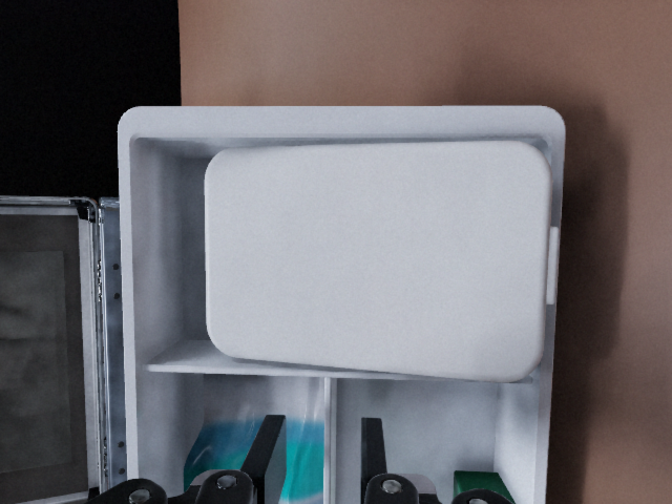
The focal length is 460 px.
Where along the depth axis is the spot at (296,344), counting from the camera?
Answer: roughly 15.4 centimetres
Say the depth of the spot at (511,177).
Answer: roughly 13.4 centimetres
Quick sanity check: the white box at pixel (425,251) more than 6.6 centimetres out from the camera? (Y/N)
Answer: Y
